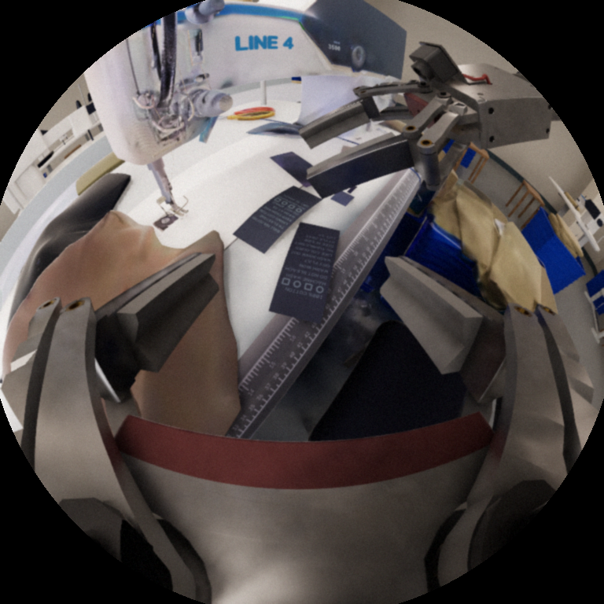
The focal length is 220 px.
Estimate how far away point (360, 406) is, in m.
0.391
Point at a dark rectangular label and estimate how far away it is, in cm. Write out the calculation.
Location: (305, 267)
Edge pixels: (283, 265), (331, 277)
Apparent size = sqrt((331 - 283)^2 + (277 - 265)^2) = 49 px
Real size: about 4.0 cm
Distance = focal length * real size / apparent size = 220 * 4.0 / 49 = 18.0 cm
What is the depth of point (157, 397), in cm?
12.1
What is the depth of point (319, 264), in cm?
17.7
